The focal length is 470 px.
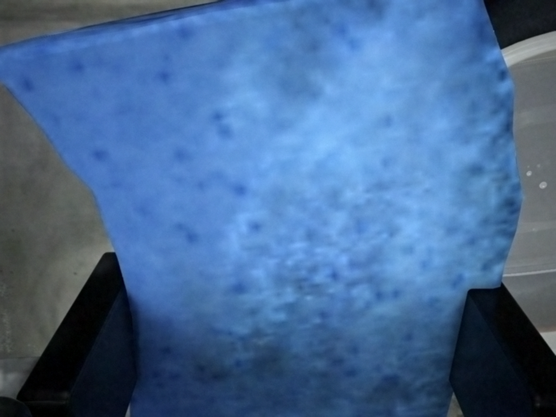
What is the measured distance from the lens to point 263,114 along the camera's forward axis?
0.067 m

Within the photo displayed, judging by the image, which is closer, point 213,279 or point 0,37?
point 213,279

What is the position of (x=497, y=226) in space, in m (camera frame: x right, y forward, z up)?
(0.035, 0.075, -0.003)

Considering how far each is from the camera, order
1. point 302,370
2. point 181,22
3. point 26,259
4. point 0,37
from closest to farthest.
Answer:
point 181,22 < point 302,370 < point 0,37 < point 26,259

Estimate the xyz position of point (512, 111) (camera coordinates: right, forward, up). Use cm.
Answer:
(3.4, 6.8, 1.4)

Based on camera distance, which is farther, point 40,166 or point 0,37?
point 40,166

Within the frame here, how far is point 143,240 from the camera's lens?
0.250ft

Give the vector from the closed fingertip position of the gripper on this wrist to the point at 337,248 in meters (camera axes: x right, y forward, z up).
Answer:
(0.007, -0.024, 0.009)

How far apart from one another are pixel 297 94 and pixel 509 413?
2.12 inches

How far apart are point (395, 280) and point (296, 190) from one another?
24 mm

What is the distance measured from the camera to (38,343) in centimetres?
33.4

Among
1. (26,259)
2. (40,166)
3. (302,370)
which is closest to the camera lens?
(302,370)

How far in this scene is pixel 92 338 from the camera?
2.73 inches

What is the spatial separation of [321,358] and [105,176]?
5.0 centimetres

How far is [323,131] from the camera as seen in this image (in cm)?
6.8

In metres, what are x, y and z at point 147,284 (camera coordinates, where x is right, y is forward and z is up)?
(-0.022, 0.080, -0.013)

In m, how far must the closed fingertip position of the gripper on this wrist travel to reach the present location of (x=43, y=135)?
0.225

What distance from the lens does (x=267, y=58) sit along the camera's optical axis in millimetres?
64

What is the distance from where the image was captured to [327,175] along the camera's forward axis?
71 mm

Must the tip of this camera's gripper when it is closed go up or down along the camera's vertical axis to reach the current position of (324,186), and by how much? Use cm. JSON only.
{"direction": "up", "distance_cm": 1.9}

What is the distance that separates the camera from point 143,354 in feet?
0.285

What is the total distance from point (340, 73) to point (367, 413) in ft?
0.220

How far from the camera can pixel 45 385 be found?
0.061 meters

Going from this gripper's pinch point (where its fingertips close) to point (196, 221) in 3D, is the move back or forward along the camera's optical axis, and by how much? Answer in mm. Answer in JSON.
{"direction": "back", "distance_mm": 27}

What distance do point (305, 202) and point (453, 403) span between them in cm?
34.6
